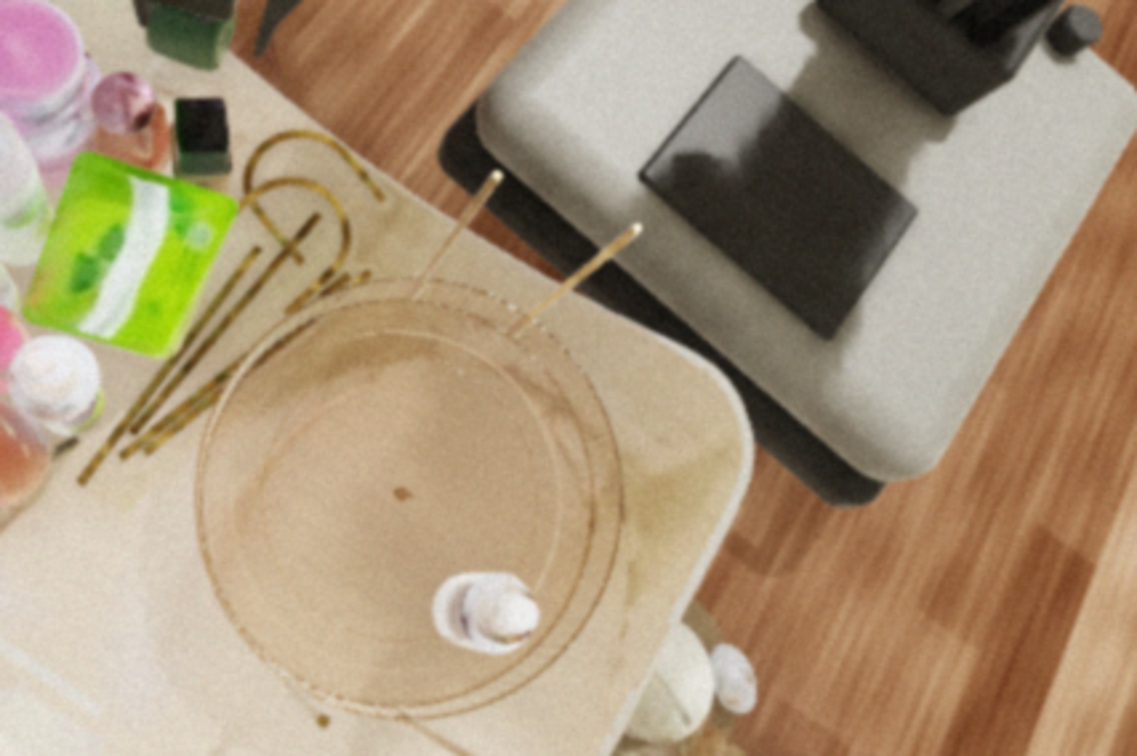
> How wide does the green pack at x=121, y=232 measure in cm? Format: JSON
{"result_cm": 8.5}
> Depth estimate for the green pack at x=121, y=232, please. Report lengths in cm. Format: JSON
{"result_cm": 57.8}
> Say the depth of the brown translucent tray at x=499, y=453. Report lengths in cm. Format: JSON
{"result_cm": 66.9}
